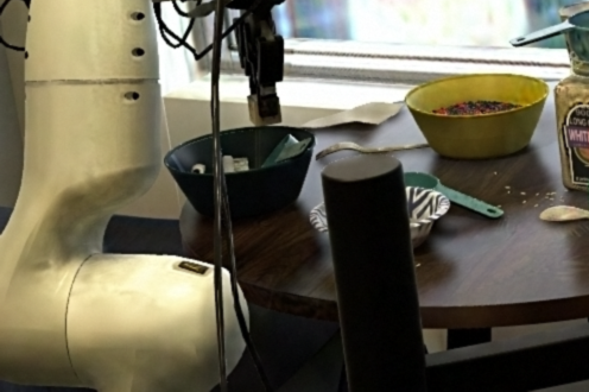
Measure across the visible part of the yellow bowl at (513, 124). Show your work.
Real span: about 15.0 cm
Opposite edges: (414, 119), (541, 112)
Span in the image = sqrt((541 - 414)^2 + (119 - 112)^2) = 127 px
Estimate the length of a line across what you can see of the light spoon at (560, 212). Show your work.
Real span: about 5.1 cm
Opposite edges: (540, 215), (587, 210)
Span in the image = sqrt((587 - 540)^2 + (215 - 210)^2) = 47 px
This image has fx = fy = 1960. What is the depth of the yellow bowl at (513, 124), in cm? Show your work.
Distance = focal length * real span / span in the image = 1960 * 15.0 / 127 = 231.5 cm
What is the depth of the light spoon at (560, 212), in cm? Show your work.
Distance = focal length * real span / span in the image = 1960 * 5.1 / 47 = 212.7 cm
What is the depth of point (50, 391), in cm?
317.5
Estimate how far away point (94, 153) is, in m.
1.545
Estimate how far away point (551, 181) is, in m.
2.214
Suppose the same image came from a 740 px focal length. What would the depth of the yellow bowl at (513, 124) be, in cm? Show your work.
Distance = focal length * real span / span in the image = 740 * 15.0 / 127 = 87.4 cm
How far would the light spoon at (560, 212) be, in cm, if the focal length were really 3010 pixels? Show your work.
Distance = focal length * real span / span in the image = 3010 * 5.1 / 47 = 326.6 cm
